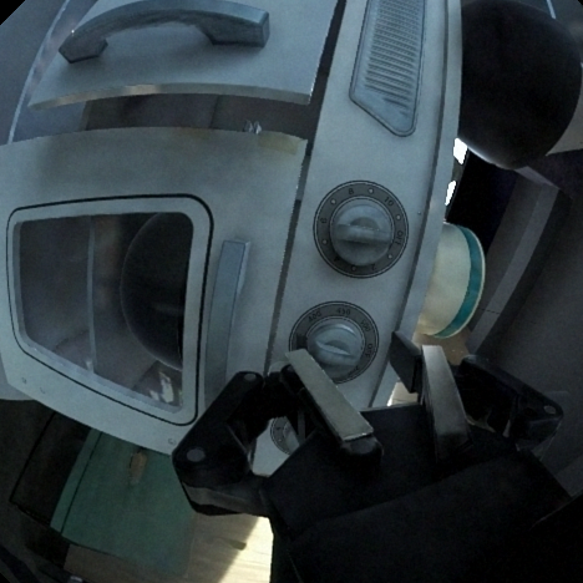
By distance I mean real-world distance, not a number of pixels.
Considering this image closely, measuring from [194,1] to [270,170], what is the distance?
0.338ft

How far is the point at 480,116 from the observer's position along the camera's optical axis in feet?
0.472

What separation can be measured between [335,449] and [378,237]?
0.113m

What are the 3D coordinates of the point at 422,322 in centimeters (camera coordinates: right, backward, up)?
(11.9, -23.5, -2.7)

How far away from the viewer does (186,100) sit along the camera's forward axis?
0.294m

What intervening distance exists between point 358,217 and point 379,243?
19mm

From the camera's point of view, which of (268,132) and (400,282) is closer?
(268,132)

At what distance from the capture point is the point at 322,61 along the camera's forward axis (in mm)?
351

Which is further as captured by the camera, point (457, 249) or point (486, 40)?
point (457, 249)

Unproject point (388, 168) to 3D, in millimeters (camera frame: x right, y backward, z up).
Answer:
(57, -151, 74)

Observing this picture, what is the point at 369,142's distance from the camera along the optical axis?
0.483 ft

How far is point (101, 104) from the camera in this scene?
15.4 cm

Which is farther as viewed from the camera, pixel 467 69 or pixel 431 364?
pixel 467 69

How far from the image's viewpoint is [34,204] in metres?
0.150

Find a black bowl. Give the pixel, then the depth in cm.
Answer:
(507, 97), 11.5 cm

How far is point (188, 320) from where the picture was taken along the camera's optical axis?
17.1 centimetres

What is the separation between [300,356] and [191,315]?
9.0 cm

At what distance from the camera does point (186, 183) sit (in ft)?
0.496
